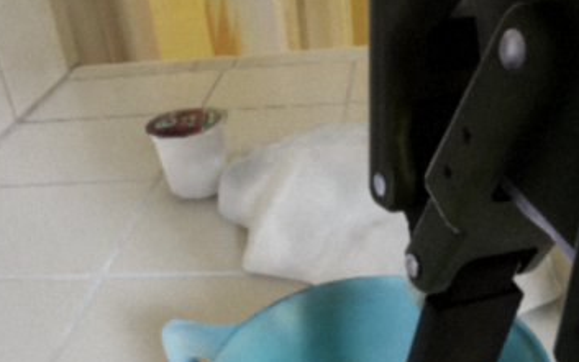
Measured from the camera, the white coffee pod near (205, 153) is 45.6cm away.
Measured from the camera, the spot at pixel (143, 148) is 55.1cm away.
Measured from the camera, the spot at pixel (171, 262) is 40.8cm away.
